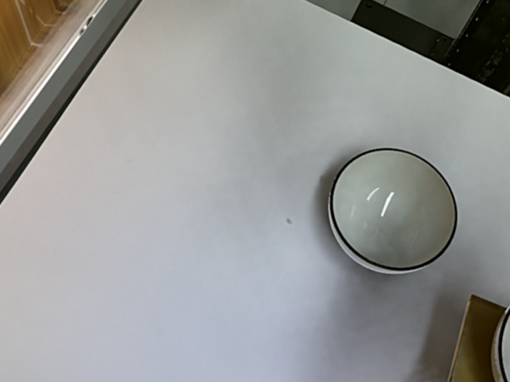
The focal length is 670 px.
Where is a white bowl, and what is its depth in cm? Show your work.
Location: (380, 219)
Endpoints: (329, 210), (457, 210)
Apparent span = 457 - 329 = 128 px
True span ≈ 11.5 cm
Distance from the camera = focal length · true span / apparent span = 670 · 11.5 / 128 = 60.2 cm
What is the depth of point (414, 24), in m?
1.28
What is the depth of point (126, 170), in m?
0.60
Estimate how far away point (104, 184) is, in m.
0.59
